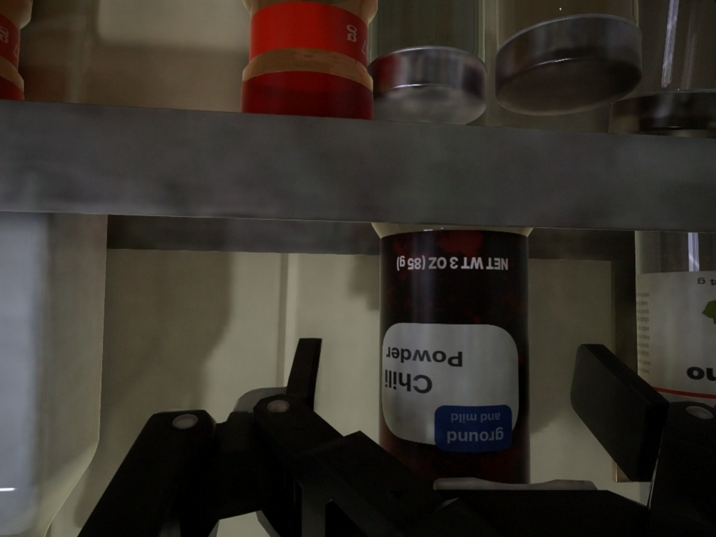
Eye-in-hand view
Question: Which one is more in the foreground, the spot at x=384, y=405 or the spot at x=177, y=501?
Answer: The spot at x=177, y=501.

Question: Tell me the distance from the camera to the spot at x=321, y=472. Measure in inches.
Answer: About 3.4 inches.

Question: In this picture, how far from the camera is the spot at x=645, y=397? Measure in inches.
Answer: About 4.9 inches.

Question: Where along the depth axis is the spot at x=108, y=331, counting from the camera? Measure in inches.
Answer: About 7.8 inches.

